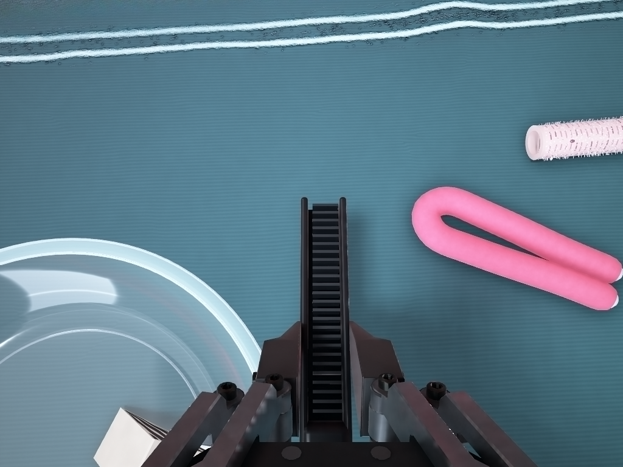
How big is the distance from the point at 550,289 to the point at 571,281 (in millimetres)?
11

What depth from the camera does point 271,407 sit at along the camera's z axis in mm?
122

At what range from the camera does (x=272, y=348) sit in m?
0.160

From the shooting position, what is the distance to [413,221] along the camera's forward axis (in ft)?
0.922

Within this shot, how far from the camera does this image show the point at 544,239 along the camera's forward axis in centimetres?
27.2

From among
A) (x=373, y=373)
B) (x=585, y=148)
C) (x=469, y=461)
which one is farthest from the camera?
(x=585, y=148)

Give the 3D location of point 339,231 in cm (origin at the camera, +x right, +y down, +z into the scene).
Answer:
(1.2, -0.1, 21.0)

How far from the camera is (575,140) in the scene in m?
0.287

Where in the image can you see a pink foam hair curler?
[567,263]

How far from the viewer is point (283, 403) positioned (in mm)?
131

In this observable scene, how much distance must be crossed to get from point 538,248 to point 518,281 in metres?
0.022

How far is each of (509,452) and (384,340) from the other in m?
0.071

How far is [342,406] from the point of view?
0.638 ft

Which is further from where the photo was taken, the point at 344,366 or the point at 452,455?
the point at 344,366

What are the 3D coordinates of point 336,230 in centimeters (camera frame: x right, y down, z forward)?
(1.1, -0.1, 21.1)

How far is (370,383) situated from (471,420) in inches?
1.52

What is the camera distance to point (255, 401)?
0.115 metres

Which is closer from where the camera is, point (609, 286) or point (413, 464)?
point (413, 464)
